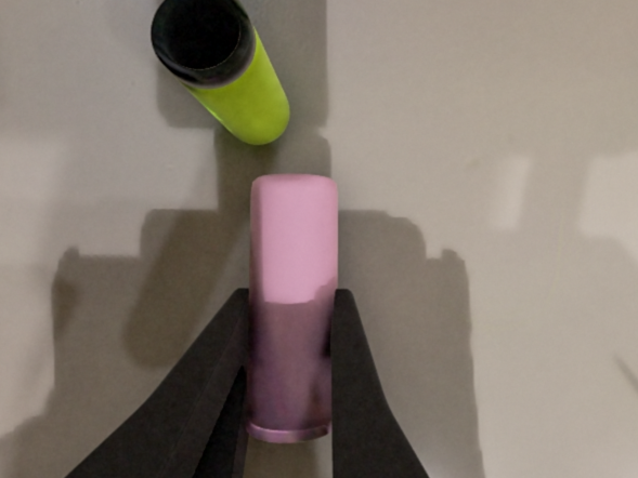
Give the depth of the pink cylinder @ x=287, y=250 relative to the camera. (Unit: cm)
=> I'd say 9.2 centimetres.
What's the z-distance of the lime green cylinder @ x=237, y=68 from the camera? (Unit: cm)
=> I'd estimate 8.4 centimetres.
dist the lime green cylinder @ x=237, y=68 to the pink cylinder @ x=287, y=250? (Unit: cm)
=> Roughly 3.4 centimetres in a straight line.
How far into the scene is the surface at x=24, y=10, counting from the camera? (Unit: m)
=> The surface at x=24, y=10 sits about 0.138 metres away.
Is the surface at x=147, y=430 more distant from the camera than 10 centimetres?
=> no
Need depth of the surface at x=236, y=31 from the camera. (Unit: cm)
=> Roughly 9.5 centimetres from the viewpoint.
